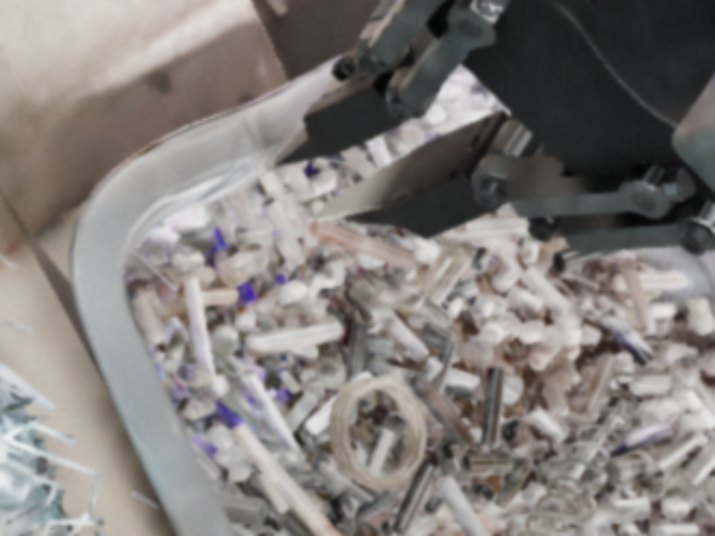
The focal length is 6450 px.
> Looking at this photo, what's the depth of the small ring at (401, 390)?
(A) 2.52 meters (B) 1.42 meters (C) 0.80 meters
B
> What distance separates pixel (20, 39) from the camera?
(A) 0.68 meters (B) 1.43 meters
B
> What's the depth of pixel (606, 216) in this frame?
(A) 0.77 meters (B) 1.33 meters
B
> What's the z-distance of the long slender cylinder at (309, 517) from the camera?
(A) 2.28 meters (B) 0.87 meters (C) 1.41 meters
C
